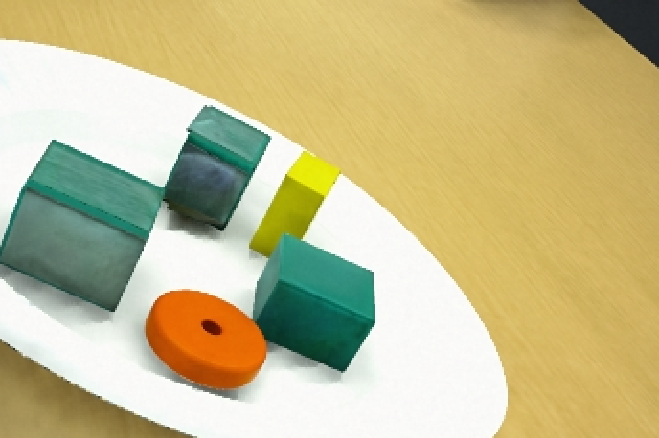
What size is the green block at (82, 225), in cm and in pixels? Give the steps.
Physical span: about 3.9 cm
Edge pixels: (17, 197), (143, 252)
Span in the image = sqrt((143 - 17)^2 + (252 - 197)^2) = 137 px
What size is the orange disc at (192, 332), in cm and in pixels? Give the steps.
Physical span: about 3.6 cm
Edge pixels: (149, 311), (260, 367)
Span in the image = sqrt((260 - 149)^2 + (367 - 311)^2) = 124 px
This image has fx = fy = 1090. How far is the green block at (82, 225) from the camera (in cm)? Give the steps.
Distance = focal length * physical span / span in the image = 1090 * 3.9 / 137 = 31.0 cm
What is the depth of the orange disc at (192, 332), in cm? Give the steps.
Distance = focal length * physical span / span in the image = 1090 * 3.6 / 124 = 31.6 cm
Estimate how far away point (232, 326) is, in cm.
33.2
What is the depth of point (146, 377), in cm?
28.5
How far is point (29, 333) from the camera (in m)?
0.275
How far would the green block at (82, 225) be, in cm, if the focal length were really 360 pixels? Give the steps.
Distance = focal length * physical span / span in the image = 360 * 3.9 / 137 = 10.2 cm
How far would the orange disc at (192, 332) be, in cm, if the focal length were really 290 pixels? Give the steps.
Distance = focal length * physical span / span in the image = 290 * 3.6 / 124 = 8.4 cm
